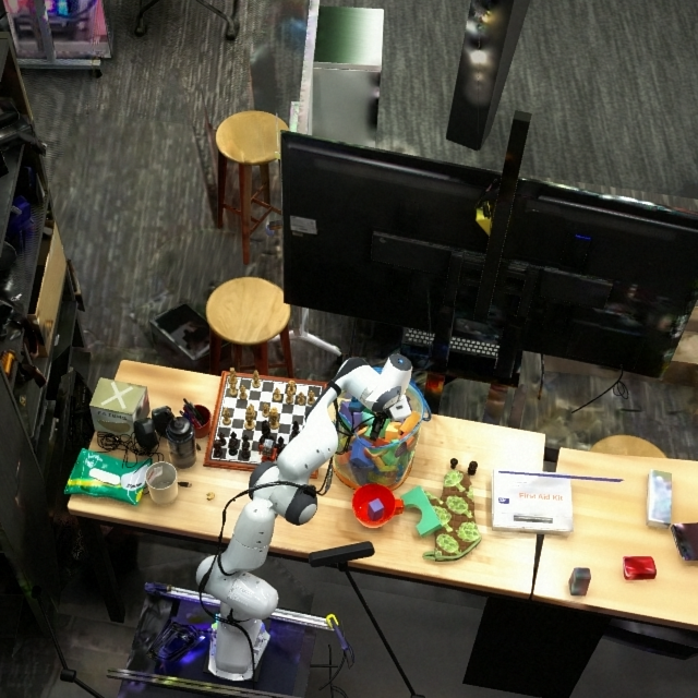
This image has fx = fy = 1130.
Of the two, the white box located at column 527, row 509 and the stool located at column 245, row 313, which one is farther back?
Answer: The stool
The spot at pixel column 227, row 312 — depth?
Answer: 4.52 m
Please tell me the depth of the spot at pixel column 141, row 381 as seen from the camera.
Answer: 3.92 m
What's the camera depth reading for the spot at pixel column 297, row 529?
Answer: 3.62 m
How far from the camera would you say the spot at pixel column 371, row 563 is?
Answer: 3.56 m
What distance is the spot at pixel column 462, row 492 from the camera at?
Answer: 3.68 m
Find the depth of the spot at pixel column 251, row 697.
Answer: 3.39 m
